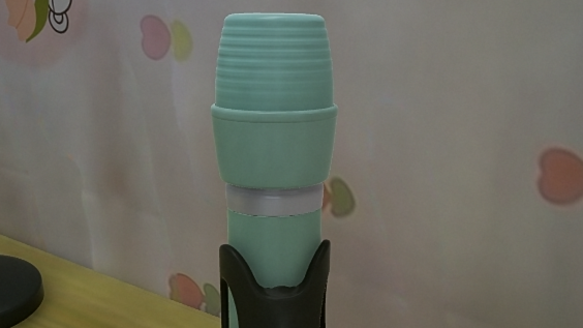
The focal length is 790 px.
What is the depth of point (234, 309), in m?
0.29
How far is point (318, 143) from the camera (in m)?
0.28
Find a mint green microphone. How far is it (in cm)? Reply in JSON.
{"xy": [271, 187], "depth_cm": 27.3}
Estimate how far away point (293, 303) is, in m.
0.28
